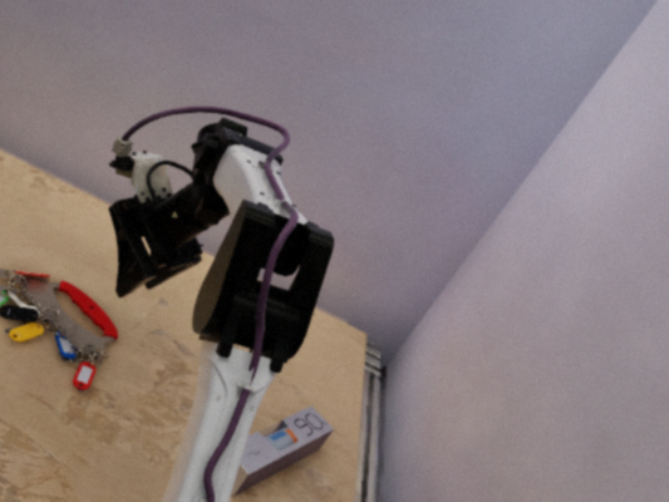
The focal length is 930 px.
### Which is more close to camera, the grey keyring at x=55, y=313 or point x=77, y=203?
the grey keyring at x=55, y=313

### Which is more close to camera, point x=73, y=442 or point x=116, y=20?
point x=73, y=442

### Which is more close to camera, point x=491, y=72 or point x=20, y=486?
point x=20, y=486

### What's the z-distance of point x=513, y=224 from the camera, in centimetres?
about 138 cm

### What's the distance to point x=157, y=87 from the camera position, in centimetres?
about 140 cm

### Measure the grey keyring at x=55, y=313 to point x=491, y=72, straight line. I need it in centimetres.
about 70 cm

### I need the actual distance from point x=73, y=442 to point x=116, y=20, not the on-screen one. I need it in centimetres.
about 63 cm

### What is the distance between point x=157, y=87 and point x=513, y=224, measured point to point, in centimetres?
about 57 cm

